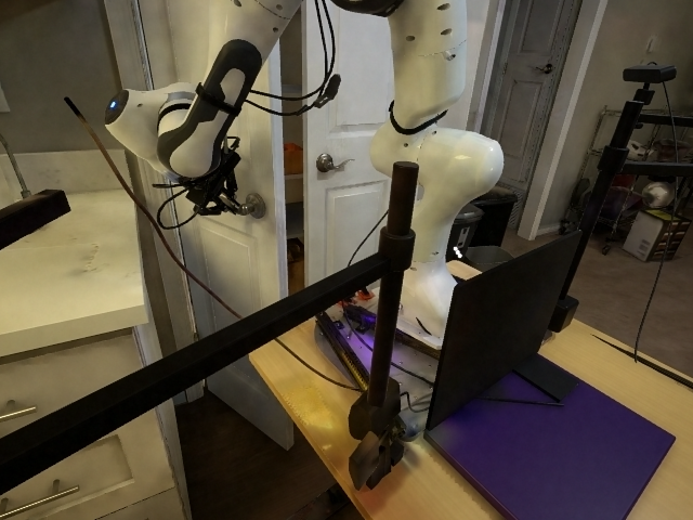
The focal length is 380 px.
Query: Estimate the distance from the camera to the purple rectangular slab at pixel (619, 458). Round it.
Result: 57 cm.
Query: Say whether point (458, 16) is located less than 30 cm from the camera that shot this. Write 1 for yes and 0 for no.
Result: 0
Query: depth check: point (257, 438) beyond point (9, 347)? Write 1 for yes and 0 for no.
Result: 1
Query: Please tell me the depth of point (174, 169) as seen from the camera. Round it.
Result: 63 cm.
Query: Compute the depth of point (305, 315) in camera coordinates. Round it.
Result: 34 cm.
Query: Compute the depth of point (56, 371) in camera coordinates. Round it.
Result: 61 cm.
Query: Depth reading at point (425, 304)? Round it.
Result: 74 cm.
